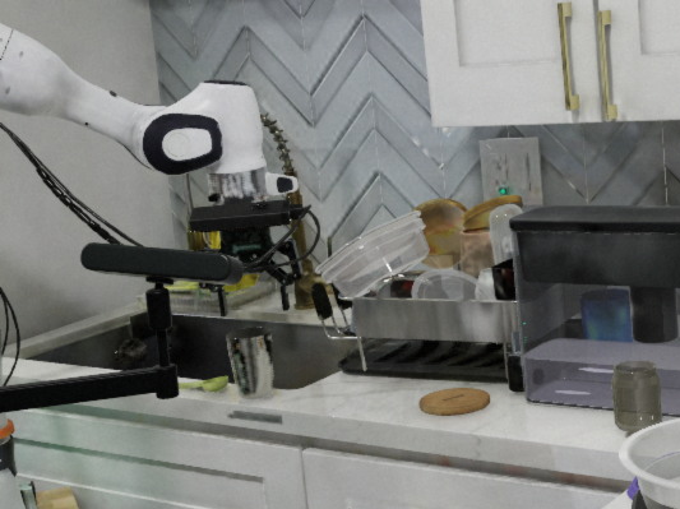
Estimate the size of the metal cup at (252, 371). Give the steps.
Real size ≈ 11.4 cm
Opposite edges: (247, 328), (256, 399)
Apparent size = √((256 - 247)² + (399 - 328)²) = 72 px
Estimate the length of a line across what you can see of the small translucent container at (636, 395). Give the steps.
Real size ≈ 6.0 cm
Opposite edges: (612, 397), (660, 395)
Apparent size = √((660 - 612)² + (397 - 395)²) = 48 px
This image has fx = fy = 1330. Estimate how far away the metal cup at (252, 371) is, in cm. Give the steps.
Depth = focal length × real size / apparent size = 1330 × 11.4 / 72 = 210.6 cm
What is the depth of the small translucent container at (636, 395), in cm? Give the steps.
Depth = focal length × real size / apparent size = 1330 × 6.0 / 48 = 166.2 cm
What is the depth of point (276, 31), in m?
2.626
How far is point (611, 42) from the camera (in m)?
1.842
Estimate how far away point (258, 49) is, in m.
2.662
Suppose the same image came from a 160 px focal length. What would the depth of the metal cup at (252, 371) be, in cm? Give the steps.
Depth = focal length × real size / apparent size = 160 × 11.4 / 72 = 25.3 cm
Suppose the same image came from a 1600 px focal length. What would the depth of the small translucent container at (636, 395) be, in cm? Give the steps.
Depth = focal length × real size / apparent size = 1600 × 6.0 / 48 = 200.0 cm
